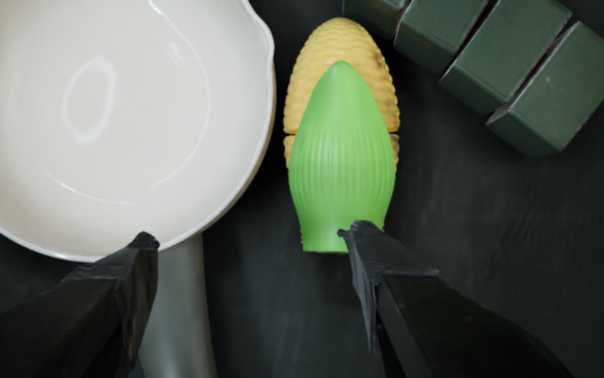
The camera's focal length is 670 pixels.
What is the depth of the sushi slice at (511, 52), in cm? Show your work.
Actual size ≈ 2.4 cm
Edge pixels: (476, 27), (533, 68)
Apparent size = √((533 - 476)² + (68 - 27)²) = 70 px
Distance = focal length × actual size / apparent size = 670 × 2.4 / 70 = 23.0 cm
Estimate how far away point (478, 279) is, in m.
0.24
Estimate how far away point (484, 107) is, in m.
0.23
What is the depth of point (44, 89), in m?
0.25
